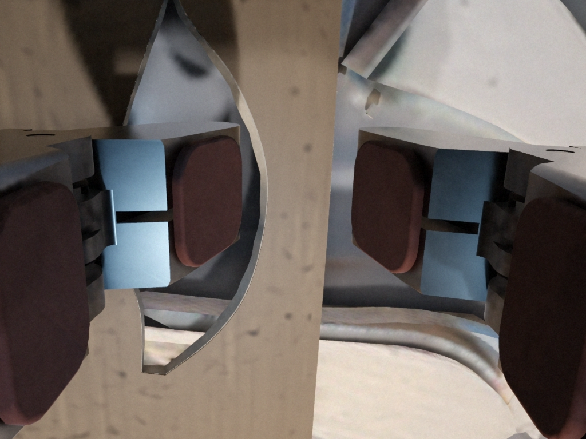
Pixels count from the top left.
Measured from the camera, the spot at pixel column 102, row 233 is 101 mm away.
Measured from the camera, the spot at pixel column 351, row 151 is 184 mm away.
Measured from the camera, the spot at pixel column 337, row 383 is 188 mm away.
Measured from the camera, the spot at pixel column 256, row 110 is 140 mm away.
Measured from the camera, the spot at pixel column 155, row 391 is 160 mm away.
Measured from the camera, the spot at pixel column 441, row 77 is 164 mm away.
